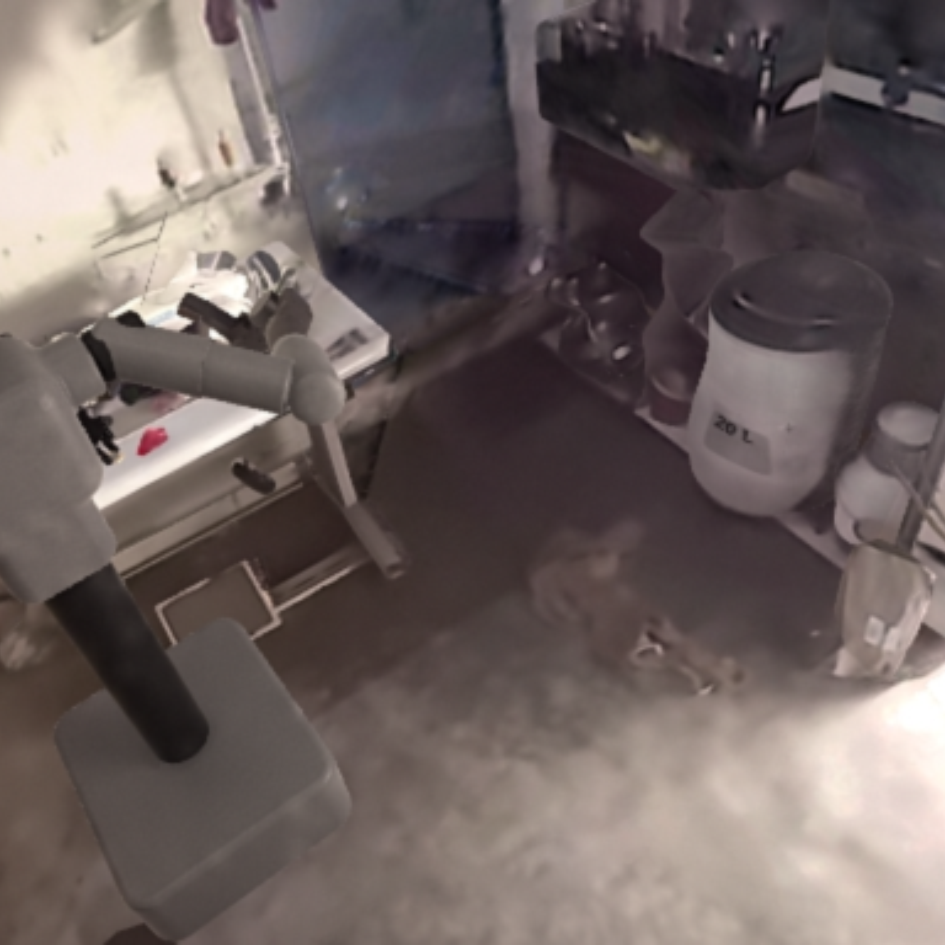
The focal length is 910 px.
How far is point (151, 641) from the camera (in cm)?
167.3
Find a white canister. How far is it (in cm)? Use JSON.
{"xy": [776, 402], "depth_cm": 200.5}
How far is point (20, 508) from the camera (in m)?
1.29
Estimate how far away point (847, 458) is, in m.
2.10
